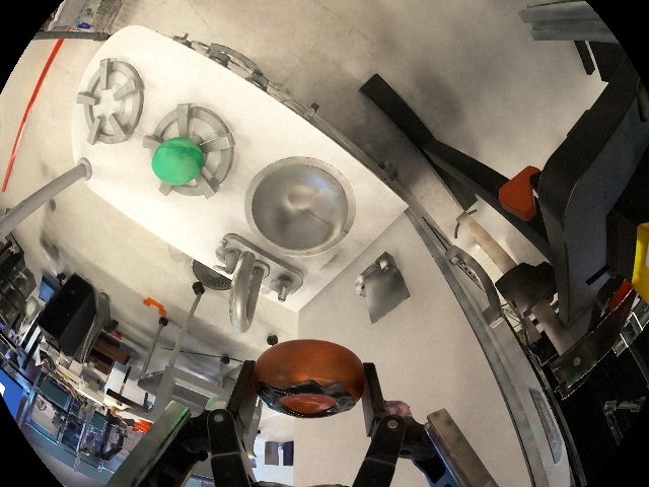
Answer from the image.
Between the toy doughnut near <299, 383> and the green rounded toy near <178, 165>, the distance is 10.2 inches.
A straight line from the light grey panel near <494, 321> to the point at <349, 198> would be 9.7 inches long.
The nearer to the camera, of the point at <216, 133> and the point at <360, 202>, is the point at <216, 133>.
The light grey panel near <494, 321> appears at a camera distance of 7.5 inches.
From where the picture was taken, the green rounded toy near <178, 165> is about 9.4 inches away.
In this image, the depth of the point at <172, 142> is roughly 9.2 inches.
